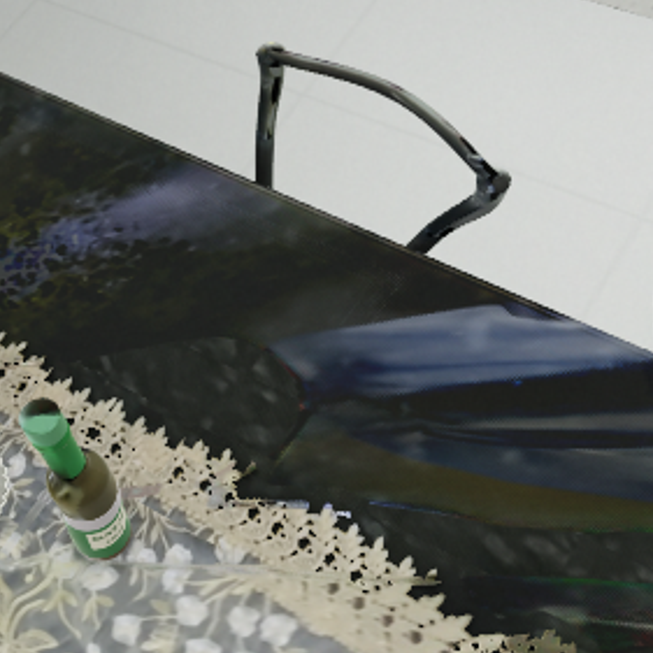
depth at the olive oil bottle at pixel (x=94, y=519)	37.3 in
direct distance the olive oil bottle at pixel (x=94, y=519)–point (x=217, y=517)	5.0 in
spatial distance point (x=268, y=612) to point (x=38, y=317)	15.7 in
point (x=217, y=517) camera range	40.5 in
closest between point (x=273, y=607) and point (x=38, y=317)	point (x=273, y=607)
